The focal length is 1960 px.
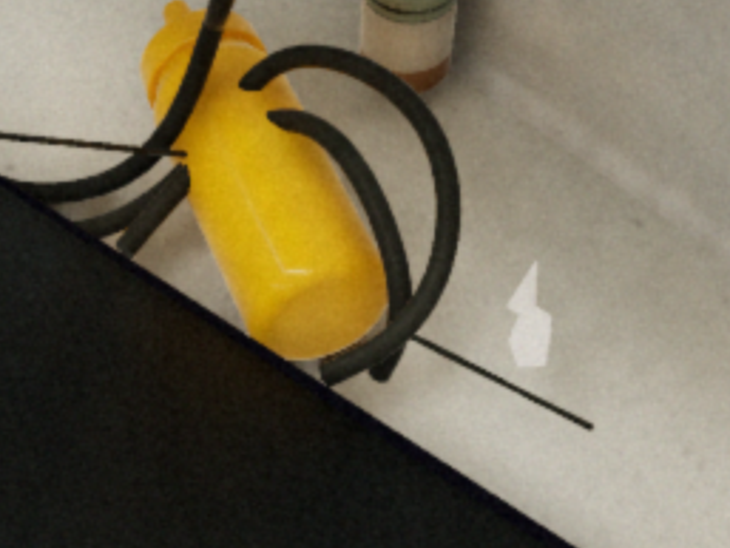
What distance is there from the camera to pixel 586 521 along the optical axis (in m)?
0.465

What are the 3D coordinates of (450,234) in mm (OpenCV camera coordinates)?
(20, -9, 462)

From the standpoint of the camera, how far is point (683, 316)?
1.660 feet

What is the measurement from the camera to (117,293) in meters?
0.471

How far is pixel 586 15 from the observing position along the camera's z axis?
20.31 inches

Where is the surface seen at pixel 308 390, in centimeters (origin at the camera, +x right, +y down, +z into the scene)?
(-1.3, 2.7, 45.9)

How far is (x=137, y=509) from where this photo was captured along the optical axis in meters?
0.405

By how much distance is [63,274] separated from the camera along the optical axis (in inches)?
18.55

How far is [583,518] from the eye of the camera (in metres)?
0.465

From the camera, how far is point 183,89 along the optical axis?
1.608 ft

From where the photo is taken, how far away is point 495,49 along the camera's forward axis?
0.551 metres
